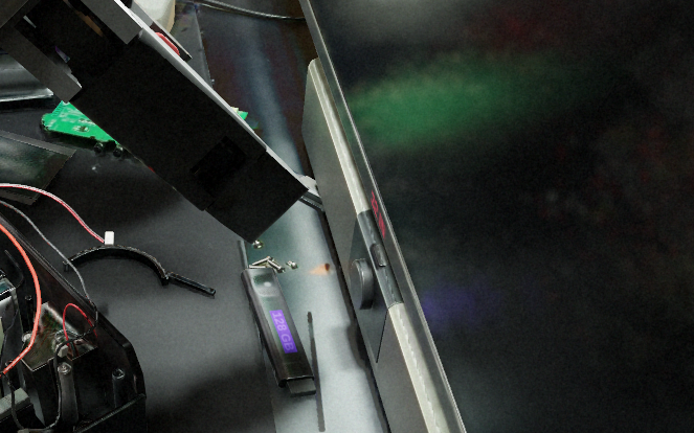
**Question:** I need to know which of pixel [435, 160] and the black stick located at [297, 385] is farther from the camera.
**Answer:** The black stick located at [297, 385]

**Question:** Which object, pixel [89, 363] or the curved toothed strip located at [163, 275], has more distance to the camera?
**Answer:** The curved toothed strip located at [163, 275]

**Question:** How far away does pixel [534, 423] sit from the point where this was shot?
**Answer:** 40.5 cm

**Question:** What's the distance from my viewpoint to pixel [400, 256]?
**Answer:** 56.2 cm

